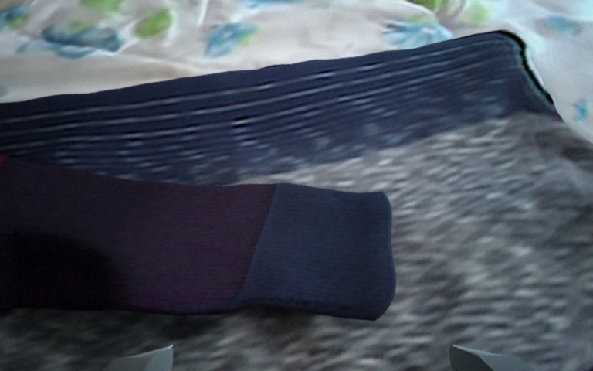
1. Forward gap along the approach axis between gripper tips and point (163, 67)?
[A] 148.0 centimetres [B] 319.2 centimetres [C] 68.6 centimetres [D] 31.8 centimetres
[D]
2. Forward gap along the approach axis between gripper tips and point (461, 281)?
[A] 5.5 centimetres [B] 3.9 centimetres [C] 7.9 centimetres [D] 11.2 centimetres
[D]
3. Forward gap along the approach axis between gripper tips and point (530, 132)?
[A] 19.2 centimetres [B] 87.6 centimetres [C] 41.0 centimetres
[A]
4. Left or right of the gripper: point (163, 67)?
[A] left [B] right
[A]
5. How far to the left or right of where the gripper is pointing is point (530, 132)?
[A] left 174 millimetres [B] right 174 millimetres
[B]
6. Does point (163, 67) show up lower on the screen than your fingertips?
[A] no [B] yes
[A]
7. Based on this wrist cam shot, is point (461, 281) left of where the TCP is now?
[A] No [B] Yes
[A]
